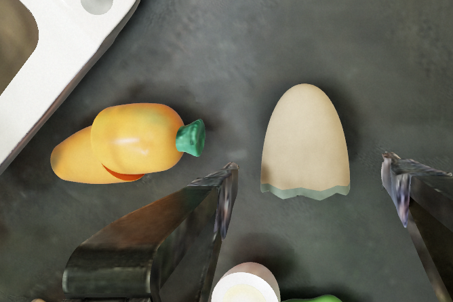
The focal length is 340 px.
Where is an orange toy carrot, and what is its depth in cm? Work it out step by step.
Pixel: (115, 138)
Edge pixels: (91, 138), (204, 138)
Size in pixels = 204 − 91 = 113 px
Physical size ≈ 5.4 cm
Depth = focal length × physical size ÷ size in pixels = 340 × 5.4 ÷ 113 = 16.2 cm
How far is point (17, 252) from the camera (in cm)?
24.1
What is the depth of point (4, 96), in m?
0.165
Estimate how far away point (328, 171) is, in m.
0.146
